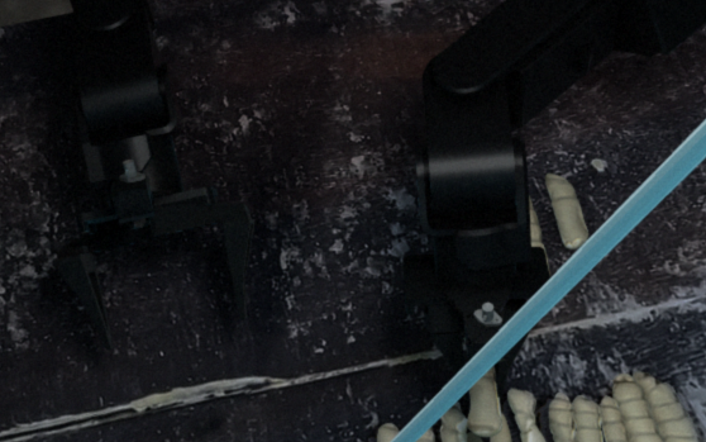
* **the spot at <583, 431> distance from lens:** 133 cm
* **the spot at <696, 399> depth (from camera):** 135 cm
* **viewer distance to the spot at <601, 150>:** 143 cm
* **depth reading for the spot at <48, 321>:** 140 cm
* **nearer the camera, the spot at <299, 94> or the spot at <649, 46>:** the spot at <649, 46>
* **the spot at <8, 300> z distance from camera:** 141 cm
* **estimated 3D distance, the spot at <583, 431> to the spot at <649, 46>:** 30 cm
